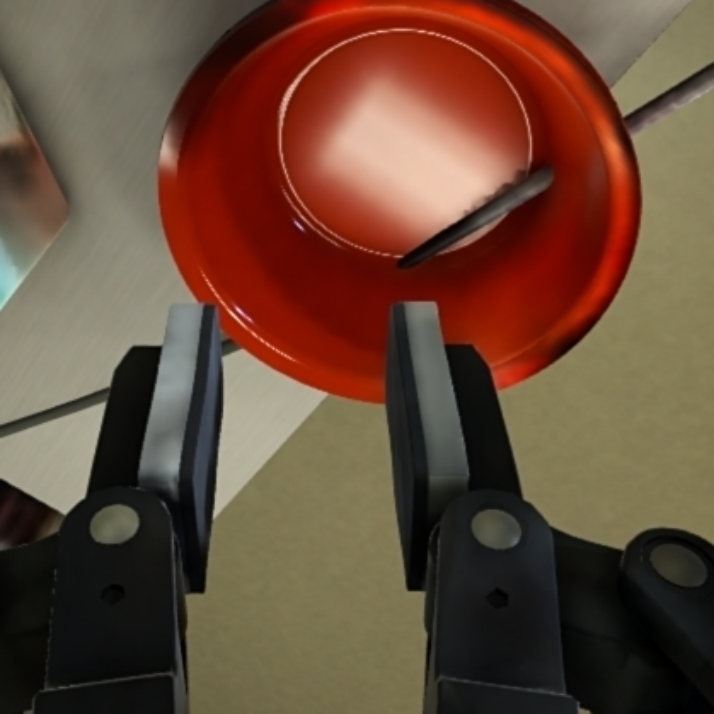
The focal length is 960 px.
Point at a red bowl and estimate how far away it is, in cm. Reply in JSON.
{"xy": [317, 118], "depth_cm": 35.6}
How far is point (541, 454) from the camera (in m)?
1.64
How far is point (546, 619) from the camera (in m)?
0.10
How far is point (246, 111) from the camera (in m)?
0.34
